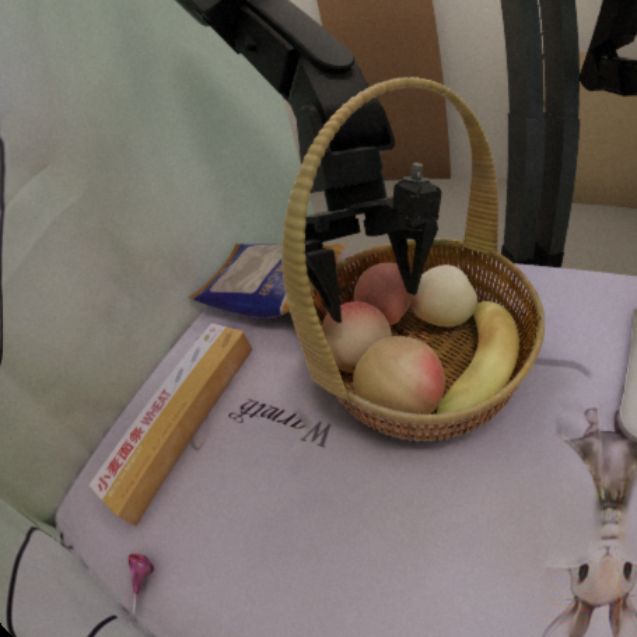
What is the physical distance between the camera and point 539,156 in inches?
19.59

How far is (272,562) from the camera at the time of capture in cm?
25.1

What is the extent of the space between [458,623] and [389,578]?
0.234 ft

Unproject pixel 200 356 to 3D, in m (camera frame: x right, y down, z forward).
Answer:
(-0.154, 0.051, 0.420)

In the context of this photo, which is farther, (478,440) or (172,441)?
(172,441)

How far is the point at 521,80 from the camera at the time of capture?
41.7 centimetres

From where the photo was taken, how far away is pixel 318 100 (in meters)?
0.236

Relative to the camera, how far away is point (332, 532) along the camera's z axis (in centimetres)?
26.2

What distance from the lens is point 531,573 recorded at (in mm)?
180

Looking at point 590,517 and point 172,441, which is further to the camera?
point 172,441

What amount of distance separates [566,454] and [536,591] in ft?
0.443

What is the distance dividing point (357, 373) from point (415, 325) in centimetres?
14.4

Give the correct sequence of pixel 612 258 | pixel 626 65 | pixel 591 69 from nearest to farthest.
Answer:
pixel 626 65, pixel 591 69, pixel 612 258

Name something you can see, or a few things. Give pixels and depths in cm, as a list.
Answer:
- cream round fruit (450,297): 34.7 cm
- woven wicker basket (332,378): 25.6 cm
- noodle box (174,398): 37.7 cm

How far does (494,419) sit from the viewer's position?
0.296m

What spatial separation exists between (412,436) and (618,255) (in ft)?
6.405

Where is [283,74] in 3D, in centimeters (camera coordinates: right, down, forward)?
(-4.1, -23.7, 26.9)

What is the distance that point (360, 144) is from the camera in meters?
0.268
